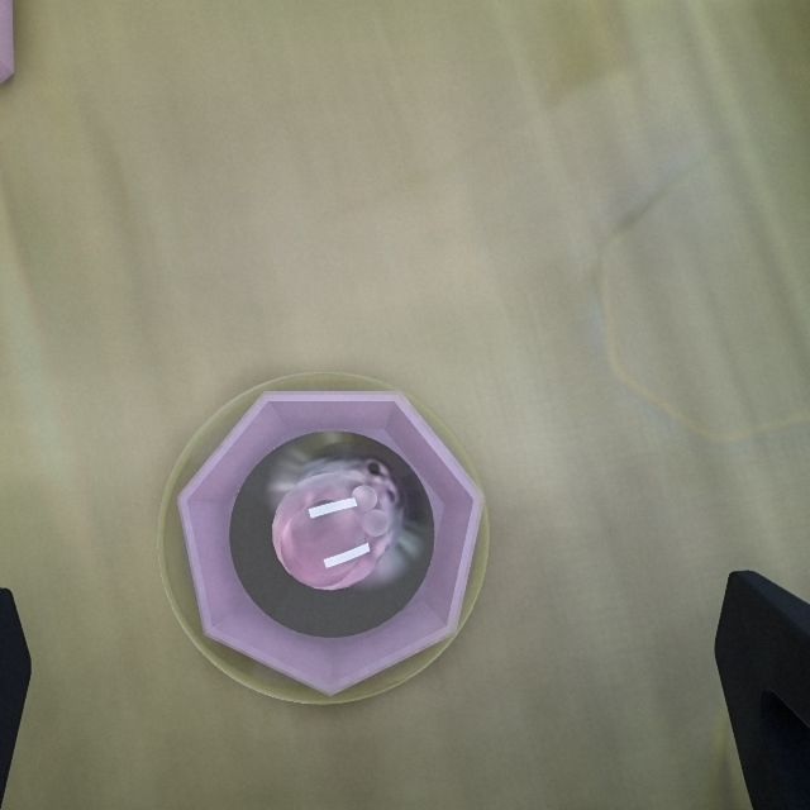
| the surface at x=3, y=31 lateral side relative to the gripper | left |
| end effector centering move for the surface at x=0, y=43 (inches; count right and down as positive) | [-2.7, -2.1] |
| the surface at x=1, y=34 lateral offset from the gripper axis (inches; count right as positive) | -2.7 |
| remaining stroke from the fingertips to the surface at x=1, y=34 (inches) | 3.7 |
